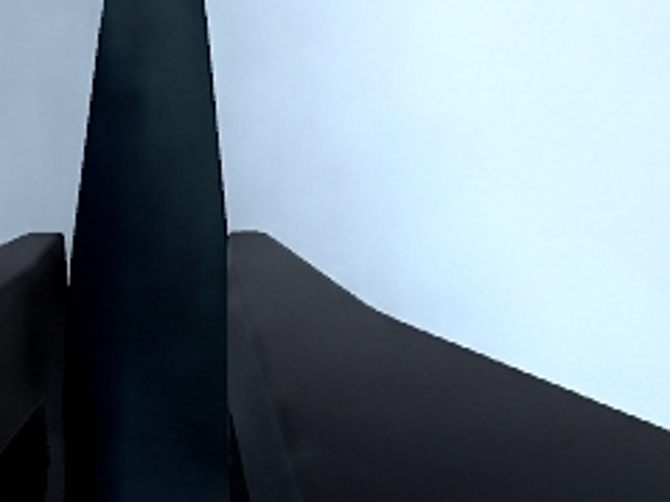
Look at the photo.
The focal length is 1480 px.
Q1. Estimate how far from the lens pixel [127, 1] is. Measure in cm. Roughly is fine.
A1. 10 centimetres.

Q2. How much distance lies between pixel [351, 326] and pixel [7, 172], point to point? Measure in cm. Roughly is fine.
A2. 10 centimetres.

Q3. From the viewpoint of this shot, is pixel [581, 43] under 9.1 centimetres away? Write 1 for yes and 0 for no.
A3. 0

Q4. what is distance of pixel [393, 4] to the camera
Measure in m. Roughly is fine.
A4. 0.17 metres.

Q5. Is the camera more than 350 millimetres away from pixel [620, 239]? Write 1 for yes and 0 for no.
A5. 0

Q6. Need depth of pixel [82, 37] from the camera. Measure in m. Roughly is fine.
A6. 0.16 metres.

